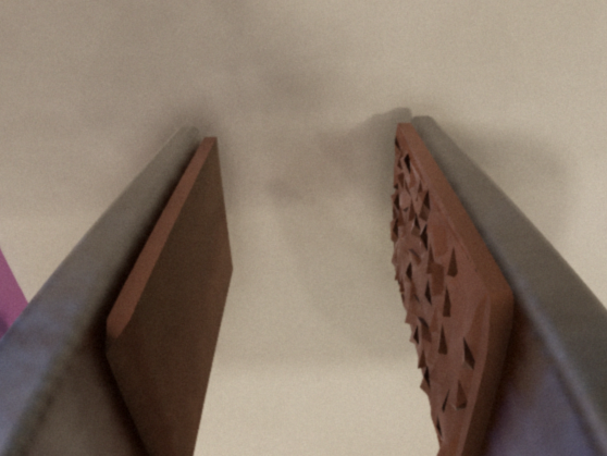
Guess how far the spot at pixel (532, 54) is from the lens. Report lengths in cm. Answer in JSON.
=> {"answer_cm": 8.2}
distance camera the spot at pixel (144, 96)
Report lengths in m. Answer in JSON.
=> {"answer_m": 0.088}
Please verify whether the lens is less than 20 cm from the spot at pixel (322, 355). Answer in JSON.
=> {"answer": true}
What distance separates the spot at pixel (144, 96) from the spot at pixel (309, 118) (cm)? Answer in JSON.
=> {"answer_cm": 2.9}
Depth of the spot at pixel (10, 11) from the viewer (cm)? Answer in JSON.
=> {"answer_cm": 7.6}
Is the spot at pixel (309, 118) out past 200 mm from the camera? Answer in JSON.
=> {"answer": false}
